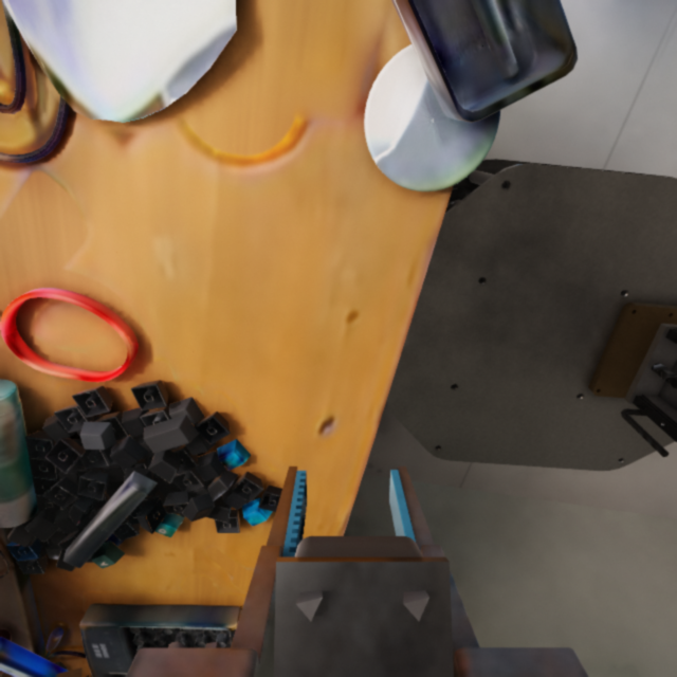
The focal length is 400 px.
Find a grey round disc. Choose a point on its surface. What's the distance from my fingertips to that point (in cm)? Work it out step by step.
Where the fingertips would meet: at (347, 485), depth ≈ 17.1 cm
Grey round disc: at (401, 125), depth ≈ 19.6 cm
Forward = object depth - fingertip depth = 19.6 - 17.1 = 2.5 cm
Right of the fingertips ≈ 2.7 cm
Down from the fingertips ≈ -16.6 cm
Straight-line distance = sqrt(forward^2 + right^2 + down^2) = sqrt(2.5^2 + 2.7^2 + (-16.6)^2) = 17.0 cm
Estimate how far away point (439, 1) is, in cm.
17.3
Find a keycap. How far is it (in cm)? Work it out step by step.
Pixel: (165, 462)
Edges: (159, 475), (171, 450)
Apparent size = sqrt((171 - 159)^2 + (475 - 450)^2) = 28 px
Physical size ≈ 1.8 cm
Depth = focal length * physical size / apparent size = 400 * 1.8 / 28 = 25.7 cm
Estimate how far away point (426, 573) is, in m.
0.063
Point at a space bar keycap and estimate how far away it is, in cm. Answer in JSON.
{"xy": [109, 517], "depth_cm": 28.2}
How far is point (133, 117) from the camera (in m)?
0.194
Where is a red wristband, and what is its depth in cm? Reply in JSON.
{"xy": [11, 309], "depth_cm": 23.4}
